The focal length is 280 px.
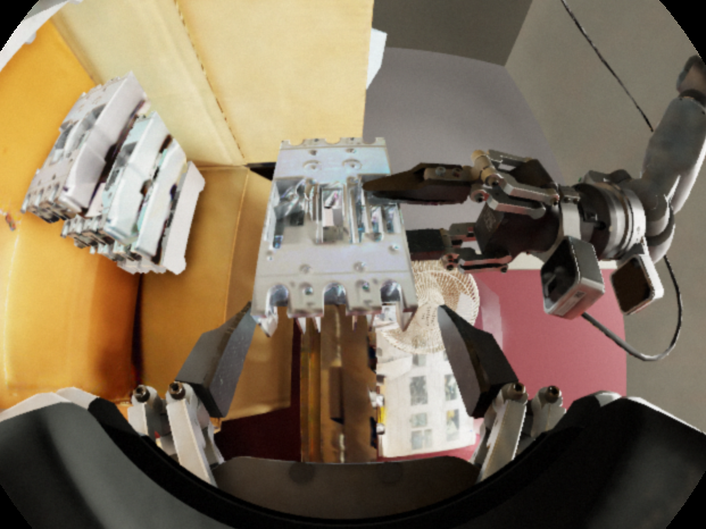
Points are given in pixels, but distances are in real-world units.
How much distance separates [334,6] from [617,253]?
30.1 cm

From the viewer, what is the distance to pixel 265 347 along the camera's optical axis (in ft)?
1.037

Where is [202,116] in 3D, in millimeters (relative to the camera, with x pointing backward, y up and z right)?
(-238, 155, -156)

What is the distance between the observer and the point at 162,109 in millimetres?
223

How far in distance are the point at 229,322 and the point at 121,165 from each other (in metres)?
0.211

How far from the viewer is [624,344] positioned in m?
0.151

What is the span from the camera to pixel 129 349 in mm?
251

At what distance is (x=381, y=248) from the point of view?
140 mm

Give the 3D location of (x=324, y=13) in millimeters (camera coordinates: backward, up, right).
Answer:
(-145, 180, -19)

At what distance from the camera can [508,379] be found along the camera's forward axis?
0.079 meters

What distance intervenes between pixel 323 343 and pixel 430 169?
245 millimetres

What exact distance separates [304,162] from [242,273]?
0.185 meters

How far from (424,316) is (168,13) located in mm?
663

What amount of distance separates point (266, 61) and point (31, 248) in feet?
0.837

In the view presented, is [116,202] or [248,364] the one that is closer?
[116,202]

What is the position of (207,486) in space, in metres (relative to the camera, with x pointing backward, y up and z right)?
(-0.011, -0.012, -0.008)

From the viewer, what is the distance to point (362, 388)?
0.311 meters

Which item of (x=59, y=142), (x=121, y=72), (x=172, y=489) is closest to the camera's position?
(x=172, y=489)

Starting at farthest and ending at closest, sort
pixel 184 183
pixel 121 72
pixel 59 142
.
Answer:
pixel 184 183, pixel 121 72, pixel 59 142

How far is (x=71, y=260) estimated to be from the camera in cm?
17.1

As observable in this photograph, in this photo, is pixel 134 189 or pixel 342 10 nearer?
pixel 342 10

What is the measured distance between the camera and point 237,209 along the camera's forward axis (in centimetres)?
31.6

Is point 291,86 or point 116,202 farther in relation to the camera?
point 291,86
